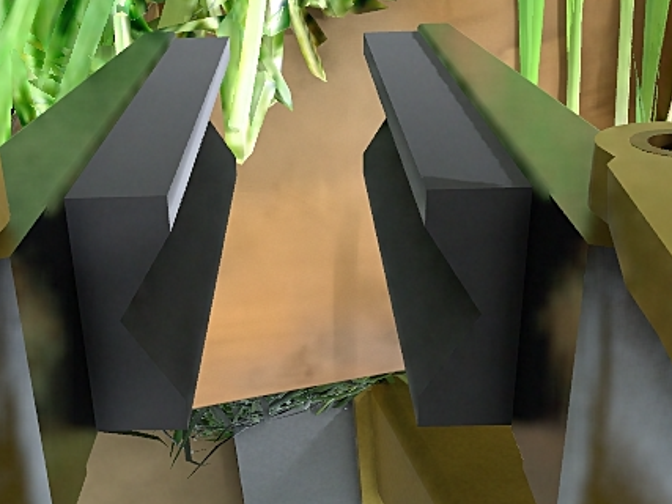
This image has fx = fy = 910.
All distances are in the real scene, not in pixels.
The spot at column 46, row 320 and the spot at column 206, row 95 sit about 0.04 m from each other.
The spot at column 301, row 446 lies at roughly 0.94 m from the camera.
The estimated depth of the spot at column 206, row 95 from the camera is 0.09 m.
Of the spot at column 208, row 65 and the spot at column 483, row 136, the one nearer the lens is the spot at column 483, row 136.
Along the camera's viewing axis, the spot at column 88, row 252 is 0.07 m out.
